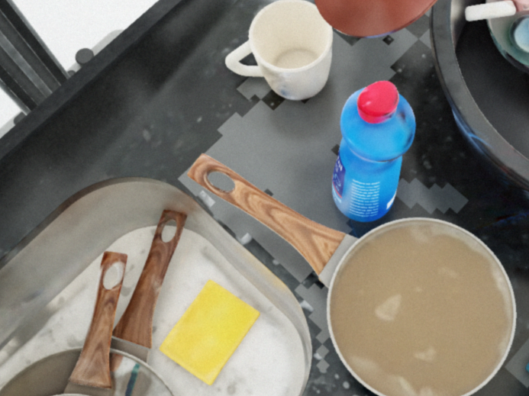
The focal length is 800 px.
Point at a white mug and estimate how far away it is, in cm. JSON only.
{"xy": [301, 45], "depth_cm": 91.4}
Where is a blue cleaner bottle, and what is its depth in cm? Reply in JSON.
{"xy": [367, 143], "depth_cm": 66.1}
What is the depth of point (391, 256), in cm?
75.9
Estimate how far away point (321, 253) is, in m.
0.77
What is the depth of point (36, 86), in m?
1.38
